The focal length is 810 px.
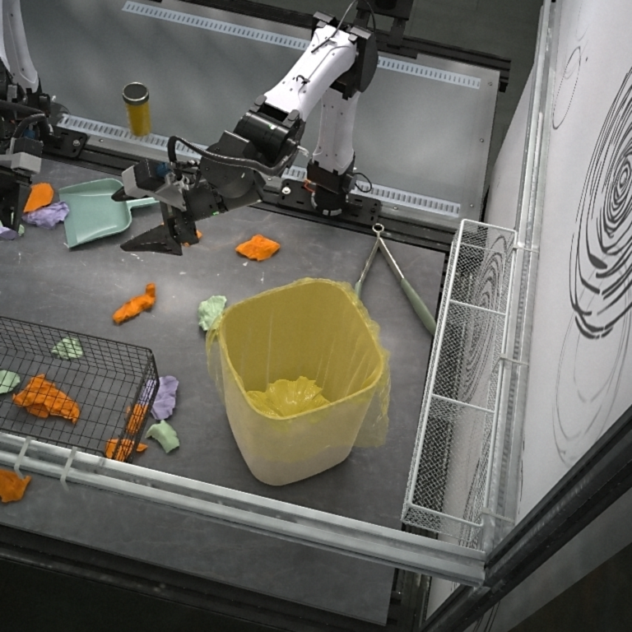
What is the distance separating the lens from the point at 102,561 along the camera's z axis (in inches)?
48.10

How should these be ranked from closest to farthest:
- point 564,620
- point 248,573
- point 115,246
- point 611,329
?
point 611,329 < point 564,620 < point 248,573 < point 115,246

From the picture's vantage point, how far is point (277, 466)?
120.4 centimetres

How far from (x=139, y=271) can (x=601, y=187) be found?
2.926 ft

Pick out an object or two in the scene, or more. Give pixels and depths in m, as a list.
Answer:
- orange paper scrap (254, 245): 1.524 m
- purple paper scrap (44, 219): 1.517 m
- wire basket (485, 513): 0.866 m

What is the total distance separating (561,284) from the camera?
36.48 inches

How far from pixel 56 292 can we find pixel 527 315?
0.85 m

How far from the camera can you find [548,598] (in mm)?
710

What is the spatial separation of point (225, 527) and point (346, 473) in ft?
0.70

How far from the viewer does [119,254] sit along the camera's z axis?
59.20 inches

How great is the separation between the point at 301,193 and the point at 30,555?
81.9 cm

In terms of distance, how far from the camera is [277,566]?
48.15 inches

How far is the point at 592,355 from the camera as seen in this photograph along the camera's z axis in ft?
2.46

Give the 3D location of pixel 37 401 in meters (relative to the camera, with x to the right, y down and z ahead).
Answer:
(-0.447, 0.137, 1.302)

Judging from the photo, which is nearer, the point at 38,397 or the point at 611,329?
the point at 611,329

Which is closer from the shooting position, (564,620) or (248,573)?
(564,620)

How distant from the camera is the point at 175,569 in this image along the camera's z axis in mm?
1210

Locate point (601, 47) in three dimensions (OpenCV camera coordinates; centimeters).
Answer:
(35.4, -33.2, 100.2)
